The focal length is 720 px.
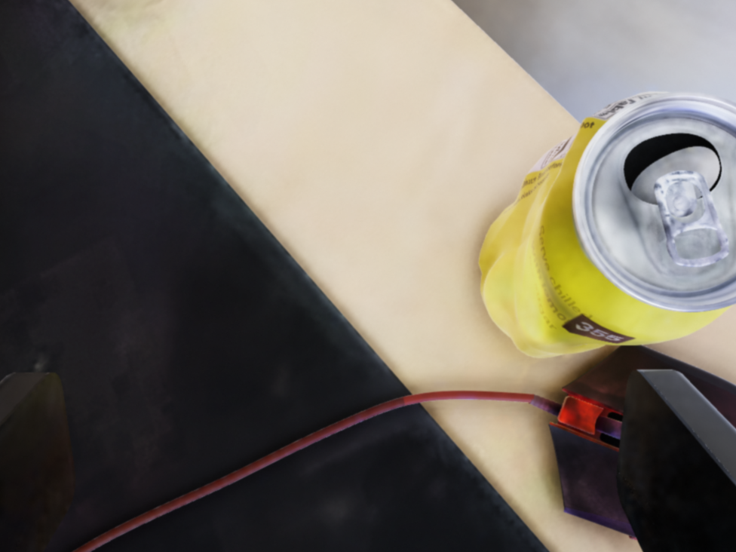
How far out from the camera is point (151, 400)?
0.908ft

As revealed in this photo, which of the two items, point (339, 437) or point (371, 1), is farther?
point (371, 1)

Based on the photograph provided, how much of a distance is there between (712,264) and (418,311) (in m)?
0.131

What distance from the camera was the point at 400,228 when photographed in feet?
0.958

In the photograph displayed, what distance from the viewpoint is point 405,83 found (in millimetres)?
300

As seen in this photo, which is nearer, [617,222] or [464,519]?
[617,222]

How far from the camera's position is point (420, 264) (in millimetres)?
290

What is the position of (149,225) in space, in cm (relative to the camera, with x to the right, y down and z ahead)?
(-8.7, -2.0, 28.6)

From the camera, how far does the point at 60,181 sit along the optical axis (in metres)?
0.288

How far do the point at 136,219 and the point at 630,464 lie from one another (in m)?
0.229

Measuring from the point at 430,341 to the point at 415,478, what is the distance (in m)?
0.053

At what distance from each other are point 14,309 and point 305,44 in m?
0.158

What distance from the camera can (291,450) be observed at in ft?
0.893

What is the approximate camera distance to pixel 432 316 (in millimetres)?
287

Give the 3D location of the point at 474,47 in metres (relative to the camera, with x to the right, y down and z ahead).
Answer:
(0.045, -0.096, 0.303)

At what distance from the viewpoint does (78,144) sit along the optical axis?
0.290 m

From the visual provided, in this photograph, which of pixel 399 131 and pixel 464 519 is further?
pixel 399 131
